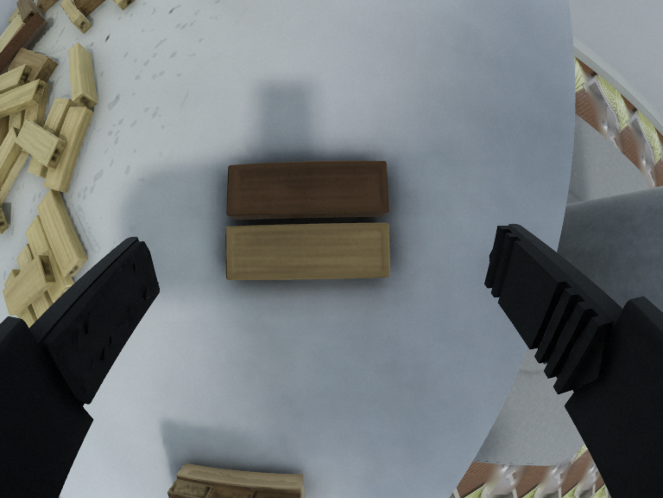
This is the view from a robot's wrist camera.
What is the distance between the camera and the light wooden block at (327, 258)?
Somewhere near 12.2 cm.
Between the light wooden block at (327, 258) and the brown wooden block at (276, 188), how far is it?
3.5 cm
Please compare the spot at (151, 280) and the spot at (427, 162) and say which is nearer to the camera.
Looks like the spot at (151, 280).
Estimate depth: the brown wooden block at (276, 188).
Its depth is about 12.3 cm.
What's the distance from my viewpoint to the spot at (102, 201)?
Estimated at 13.6 cm.
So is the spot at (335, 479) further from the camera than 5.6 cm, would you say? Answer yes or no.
Yes
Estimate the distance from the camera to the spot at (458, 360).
Around 13.5 cm.
